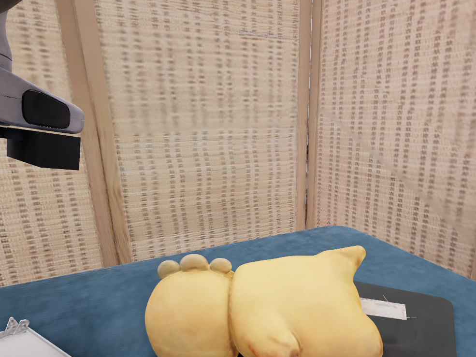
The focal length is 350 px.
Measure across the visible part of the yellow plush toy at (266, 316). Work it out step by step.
Real size ≈ 23.7 cm
Endpoints: (145, 323), (405, 309)
Apparent size = sqrt((405 - 145)^2 + (323 - 309)^2) = 260 px
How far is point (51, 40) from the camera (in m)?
0.638
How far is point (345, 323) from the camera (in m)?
0.271
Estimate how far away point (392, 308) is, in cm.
33.4
